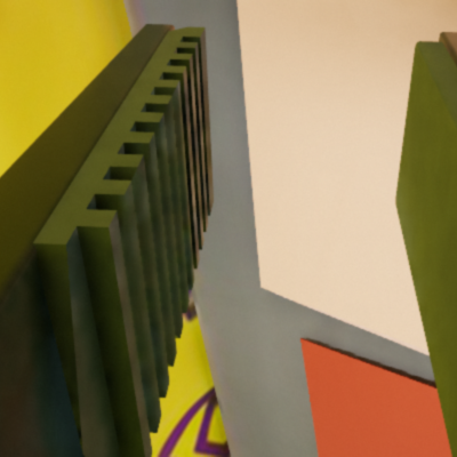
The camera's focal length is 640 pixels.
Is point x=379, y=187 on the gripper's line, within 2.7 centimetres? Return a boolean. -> false
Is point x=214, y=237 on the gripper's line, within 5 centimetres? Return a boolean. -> false
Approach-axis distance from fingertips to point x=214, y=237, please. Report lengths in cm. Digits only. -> 12.8
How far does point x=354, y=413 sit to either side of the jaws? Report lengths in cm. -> 2.1 right
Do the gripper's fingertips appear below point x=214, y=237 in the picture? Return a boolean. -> false
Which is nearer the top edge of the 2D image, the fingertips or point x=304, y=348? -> the fingertips
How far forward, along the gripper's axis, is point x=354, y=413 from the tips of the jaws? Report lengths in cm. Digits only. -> 8.9
